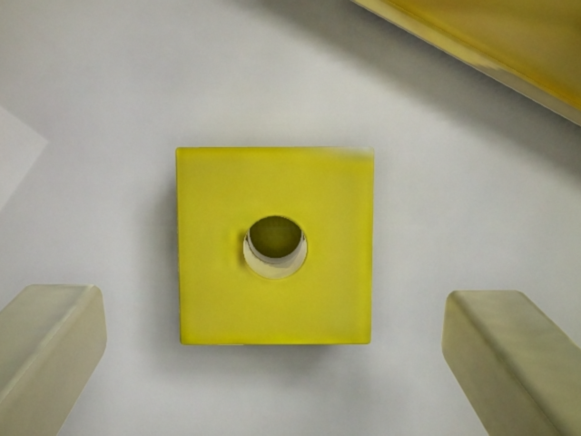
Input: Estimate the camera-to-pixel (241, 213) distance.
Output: roughly 0.133 metres
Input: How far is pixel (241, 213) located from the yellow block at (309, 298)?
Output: roughly 0.028 metres
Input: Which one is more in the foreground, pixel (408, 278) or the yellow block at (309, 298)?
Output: the yellow block at (309, 298)
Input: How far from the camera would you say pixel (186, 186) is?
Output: roughly 0.132 metres
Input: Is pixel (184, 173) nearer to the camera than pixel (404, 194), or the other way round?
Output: pixel (184, 173)
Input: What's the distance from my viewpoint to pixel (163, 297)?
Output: roughly 0.166 metres
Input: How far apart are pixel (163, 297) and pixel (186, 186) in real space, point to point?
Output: roughly 0.049 metres
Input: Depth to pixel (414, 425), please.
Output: roughly 0.173 metres
